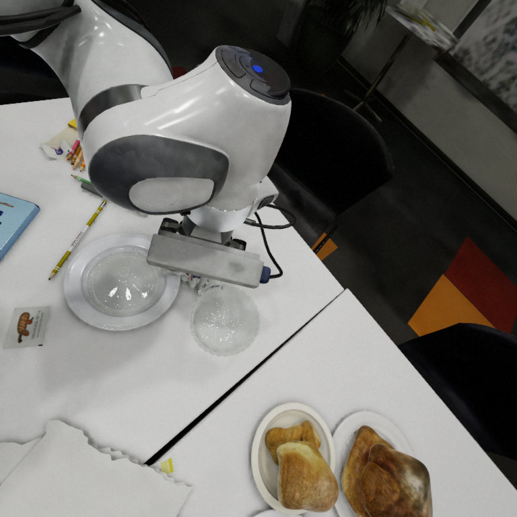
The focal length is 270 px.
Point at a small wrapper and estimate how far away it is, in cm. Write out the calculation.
Location: (23, 325)
Edges: (22, 347), (30, 307)
Apparent size = sqrt((30 - 22)**2 + (347 - 307)**2) = 41 px
True size ~ 6.2 cm
Depth = focal length * true size / apparent size = 270 * 6.2 / 41 = 40.8 cm
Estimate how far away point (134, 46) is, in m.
0.23
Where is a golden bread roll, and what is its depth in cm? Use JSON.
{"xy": [298, 487], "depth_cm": 37.9}
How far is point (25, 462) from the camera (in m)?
0.35
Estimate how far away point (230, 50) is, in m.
0.21
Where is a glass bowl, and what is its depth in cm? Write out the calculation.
Location: (218, 323)
Edges: (224, 284), (224, 356)
Apparent size = 356 - 284 = 72 px
True size ~ 12.5 cm
Depth = focal length * true size / apparent size = 270 * 12.5 / 72 = 46.9 cm
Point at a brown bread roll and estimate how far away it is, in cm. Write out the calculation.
Location: (388, 469)
Edges: (360, 480), (430, 480)
Apparent size = 430 - 360 = 70 px
True size ~ 10.7 cm
Depth = focal length * true size / apparent size = 270 * 10.7 / 70 = 41.3 cm
